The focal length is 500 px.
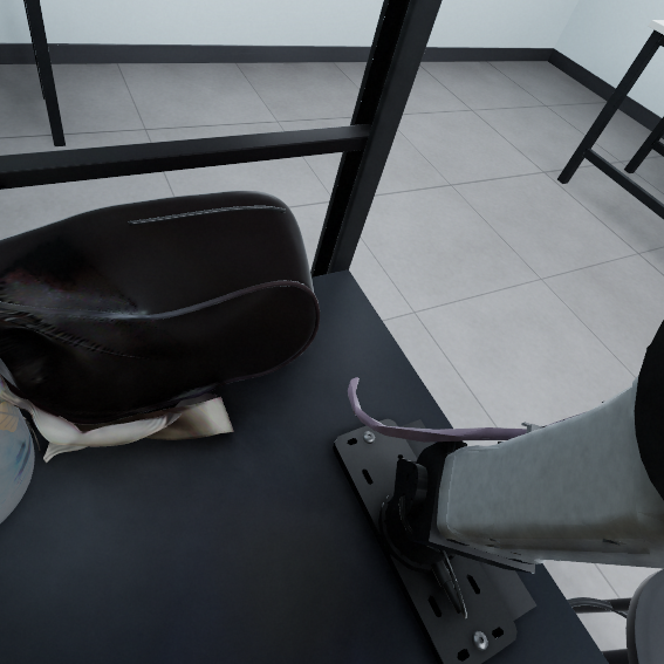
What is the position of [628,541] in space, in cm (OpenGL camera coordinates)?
(9.8, -6.8, -17.9)

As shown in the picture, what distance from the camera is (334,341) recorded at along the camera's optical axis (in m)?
0.575

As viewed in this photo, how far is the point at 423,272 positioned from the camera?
182.1cm

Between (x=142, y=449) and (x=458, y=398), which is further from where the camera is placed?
(x=458, y=398)

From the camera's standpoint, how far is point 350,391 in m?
0.421

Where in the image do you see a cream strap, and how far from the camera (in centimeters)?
(209, 413), 46.2 centimeters

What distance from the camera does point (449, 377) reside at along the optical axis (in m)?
1.547

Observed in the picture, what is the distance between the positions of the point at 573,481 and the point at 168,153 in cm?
39.1

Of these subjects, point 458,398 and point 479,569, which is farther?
point 458,398

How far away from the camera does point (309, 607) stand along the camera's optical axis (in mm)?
410

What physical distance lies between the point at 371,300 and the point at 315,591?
1305 millimetres

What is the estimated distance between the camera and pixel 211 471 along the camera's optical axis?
0.454 metres

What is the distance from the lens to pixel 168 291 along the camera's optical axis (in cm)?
41.0

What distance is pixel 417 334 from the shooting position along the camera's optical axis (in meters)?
1.627

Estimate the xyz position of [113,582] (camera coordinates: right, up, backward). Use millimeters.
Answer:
(-164, -185, -387)

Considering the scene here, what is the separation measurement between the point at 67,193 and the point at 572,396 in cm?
178.5

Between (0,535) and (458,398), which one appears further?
(458,398)

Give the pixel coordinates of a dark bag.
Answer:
[193, 315]

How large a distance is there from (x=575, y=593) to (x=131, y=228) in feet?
4.264
